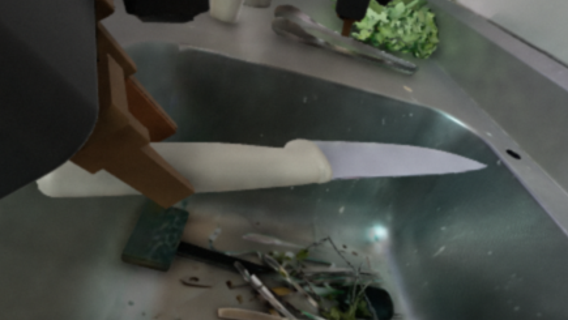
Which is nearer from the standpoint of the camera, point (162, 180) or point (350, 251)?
point (162, 180)

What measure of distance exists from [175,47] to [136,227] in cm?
26.8

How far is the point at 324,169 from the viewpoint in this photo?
0.614 feet

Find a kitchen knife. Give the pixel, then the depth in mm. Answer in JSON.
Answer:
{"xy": [252, 162], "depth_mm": 165}

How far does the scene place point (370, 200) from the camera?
64.8 centimetres

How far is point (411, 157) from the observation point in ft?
0.808

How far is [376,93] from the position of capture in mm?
512

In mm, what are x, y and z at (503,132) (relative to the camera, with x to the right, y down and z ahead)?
(366, -46, 537)

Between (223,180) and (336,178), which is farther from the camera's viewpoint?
(336,178)

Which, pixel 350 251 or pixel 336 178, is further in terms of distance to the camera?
pixel 350 251

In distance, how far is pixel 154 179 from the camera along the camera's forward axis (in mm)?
130

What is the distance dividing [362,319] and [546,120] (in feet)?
1.335

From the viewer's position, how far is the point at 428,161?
0.251 metres

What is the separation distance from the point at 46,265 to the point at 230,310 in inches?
10.30

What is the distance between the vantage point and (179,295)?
0.498m

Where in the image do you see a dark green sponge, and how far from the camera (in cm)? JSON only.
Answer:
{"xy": [166, 226], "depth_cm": 54.9}

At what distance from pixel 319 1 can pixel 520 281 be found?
0.787m

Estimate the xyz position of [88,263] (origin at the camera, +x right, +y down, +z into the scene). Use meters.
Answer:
(-0.216, 0.114, 0.407)

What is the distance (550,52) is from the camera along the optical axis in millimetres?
493
